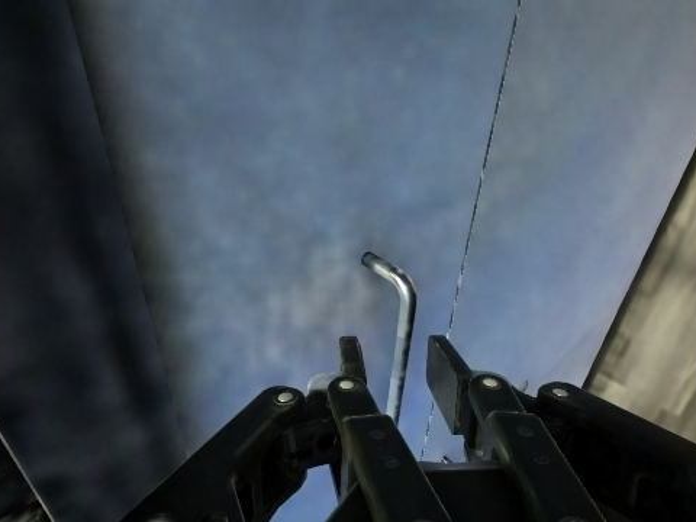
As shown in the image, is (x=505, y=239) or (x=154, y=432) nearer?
(x=154, y=432)

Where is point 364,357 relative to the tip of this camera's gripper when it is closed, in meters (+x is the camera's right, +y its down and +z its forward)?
(-0.009, 0.009, 0.037)

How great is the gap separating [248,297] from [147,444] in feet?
0.178

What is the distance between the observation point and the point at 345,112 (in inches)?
5.25

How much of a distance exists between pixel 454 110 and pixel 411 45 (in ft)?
0.136

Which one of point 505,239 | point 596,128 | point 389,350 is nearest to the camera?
point 389,350

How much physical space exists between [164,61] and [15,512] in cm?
21.5

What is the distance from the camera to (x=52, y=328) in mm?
89

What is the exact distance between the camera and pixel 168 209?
0.346 ft

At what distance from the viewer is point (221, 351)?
0.138 m

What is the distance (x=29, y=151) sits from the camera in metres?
0.074

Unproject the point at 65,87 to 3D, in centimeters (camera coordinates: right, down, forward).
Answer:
(-5.4, -3.3, 7.4)

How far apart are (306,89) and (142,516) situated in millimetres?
113

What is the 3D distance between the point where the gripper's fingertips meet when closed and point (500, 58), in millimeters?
140

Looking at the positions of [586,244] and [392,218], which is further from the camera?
[586,244]

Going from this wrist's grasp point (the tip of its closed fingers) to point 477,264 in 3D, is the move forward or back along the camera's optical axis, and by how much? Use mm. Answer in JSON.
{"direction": "forward", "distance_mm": 82}

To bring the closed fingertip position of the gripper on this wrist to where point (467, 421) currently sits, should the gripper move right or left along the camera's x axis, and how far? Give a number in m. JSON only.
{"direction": "right", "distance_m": 0.020}

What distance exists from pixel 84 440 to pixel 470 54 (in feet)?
0.622

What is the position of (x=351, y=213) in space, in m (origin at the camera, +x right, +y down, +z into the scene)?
(0.001, -0.018, 0.155)

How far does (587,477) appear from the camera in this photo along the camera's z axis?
117mm

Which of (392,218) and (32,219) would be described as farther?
(392,218)

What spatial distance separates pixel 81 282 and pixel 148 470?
7.2 centimetres

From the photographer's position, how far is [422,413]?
29.3 cm

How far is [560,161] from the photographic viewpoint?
273 mm

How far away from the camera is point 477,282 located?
10.29 inches

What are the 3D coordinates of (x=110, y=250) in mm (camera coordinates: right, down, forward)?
(-55, -3, 91)

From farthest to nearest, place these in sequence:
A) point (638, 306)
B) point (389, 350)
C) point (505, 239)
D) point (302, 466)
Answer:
point (638, 306) → point (505, 239) → point (389, 350) → point (302, 466)
